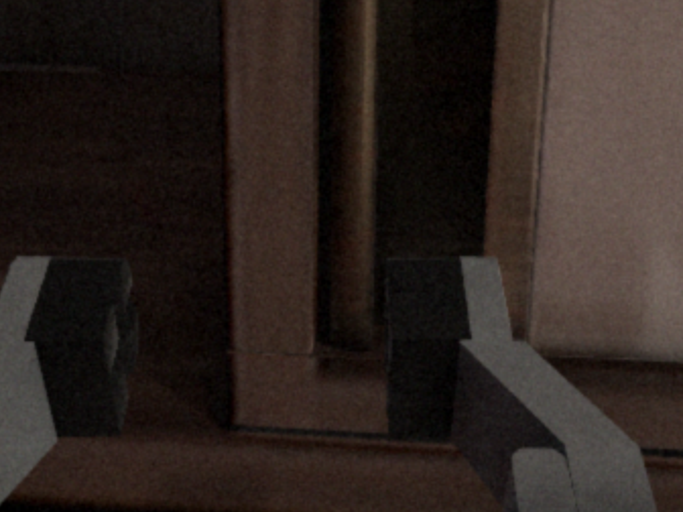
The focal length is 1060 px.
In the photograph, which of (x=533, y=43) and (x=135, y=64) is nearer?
(x=533, y=43)

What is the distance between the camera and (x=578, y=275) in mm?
194

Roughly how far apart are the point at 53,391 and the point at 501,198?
8.9cm

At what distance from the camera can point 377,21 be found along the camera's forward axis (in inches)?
7.06

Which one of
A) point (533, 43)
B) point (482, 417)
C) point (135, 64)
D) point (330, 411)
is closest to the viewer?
point (482, 417)

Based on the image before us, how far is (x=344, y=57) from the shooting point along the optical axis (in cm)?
18.2

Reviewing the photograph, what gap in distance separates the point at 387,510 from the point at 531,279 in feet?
0.173

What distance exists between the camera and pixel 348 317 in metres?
0.199

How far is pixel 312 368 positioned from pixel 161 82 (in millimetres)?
324

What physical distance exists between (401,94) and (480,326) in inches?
3.02

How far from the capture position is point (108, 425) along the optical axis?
13.8cm

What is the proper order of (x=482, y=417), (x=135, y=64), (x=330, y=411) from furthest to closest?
(x=135, y=64), (x=330, y=411), (x=482, y=417)

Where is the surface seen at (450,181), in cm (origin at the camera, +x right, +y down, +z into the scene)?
(2.1, -1.4, 20.1)

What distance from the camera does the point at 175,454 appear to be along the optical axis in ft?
0.677

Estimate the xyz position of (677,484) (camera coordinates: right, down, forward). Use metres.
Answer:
(0.062, 0.042, 0.200)

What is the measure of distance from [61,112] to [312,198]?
0.912ft

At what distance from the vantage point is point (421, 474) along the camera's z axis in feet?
0.669

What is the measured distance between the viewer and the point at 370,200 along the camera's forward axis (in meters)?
0.191

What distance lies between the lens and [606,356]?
0.199 m

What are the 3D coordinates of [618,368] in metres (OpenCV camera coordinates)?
(0.051, 0.021, 0.197)

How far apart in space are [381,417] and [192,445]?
0.036m

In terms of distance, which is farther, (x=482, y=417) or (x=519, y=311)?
(x=519, y=311)

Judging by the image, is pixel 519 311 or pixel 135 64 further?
pixel 135 64
